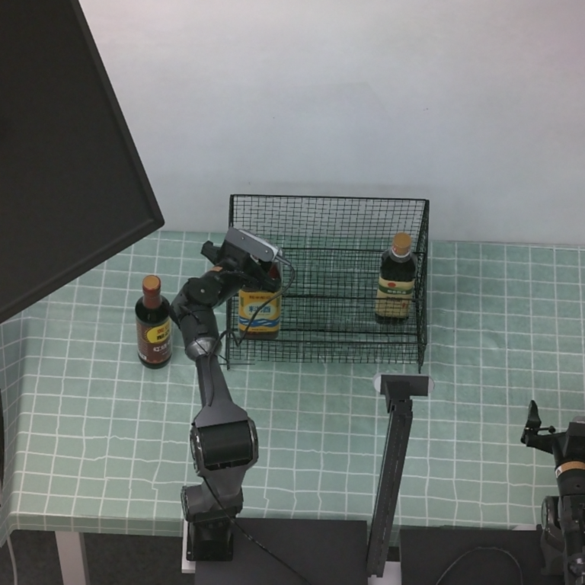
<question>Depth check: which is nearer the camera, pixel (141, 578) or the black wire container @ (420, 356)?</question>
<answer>the black wire container @ (420, 356)</answer>
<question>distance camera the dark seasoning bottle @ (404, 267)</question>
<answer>about 10.4 feet</answer>
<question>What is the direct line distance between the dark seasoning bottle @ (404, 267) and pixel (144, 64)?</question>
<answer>about 1.9 feet</answer>
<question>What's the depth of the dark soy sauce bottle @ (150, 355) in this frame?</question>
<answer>about 10.7 feet</answer>
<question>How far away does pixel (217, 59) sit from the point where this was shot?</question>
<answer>about 10.0 feet</answer>
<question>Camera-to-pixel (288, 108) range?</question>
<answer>about 10.4 feet</answer>
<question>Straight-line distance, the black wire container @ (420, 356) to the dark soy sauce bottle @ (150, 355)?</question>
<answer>about 1.6 feet</answer>
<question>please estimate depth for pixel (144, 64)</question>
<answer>about 10.1 feet</answer>
